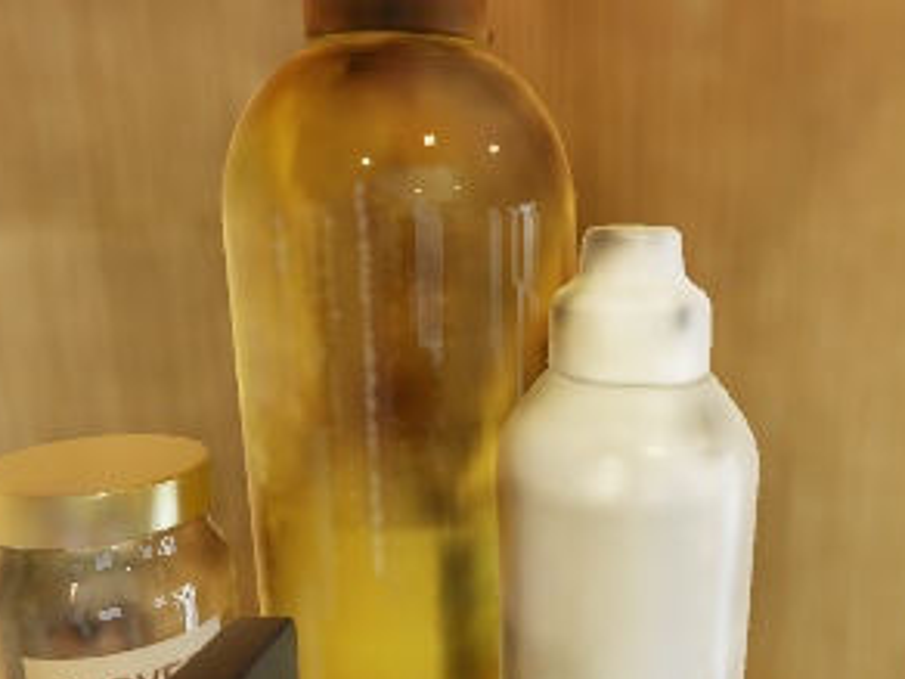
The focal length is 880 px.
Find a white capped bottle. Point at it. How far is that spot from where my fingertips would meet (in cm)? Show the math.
Where the fingertips would meet: at (606, 671), depth: about 11.2 cm
White capped bottle: at (658, 479), depth: about 16.7 cm
Ahead = object depth - fingertip depth = 16.7 - 11.2 = 5.5 cm
Right of the fingertips: about 1.3 cm
Down from the fingertips: about -2.3 cm
Total distance = sqrt(ahead^2 + right^2 + down^2) = sqrt(5.5^2 + 1.3^2 + (-2.3)^2) = 6.1 cm
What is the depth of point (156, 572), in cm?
21.6
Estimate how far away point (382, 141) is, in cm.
19.8
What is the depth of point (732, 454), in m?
0.175
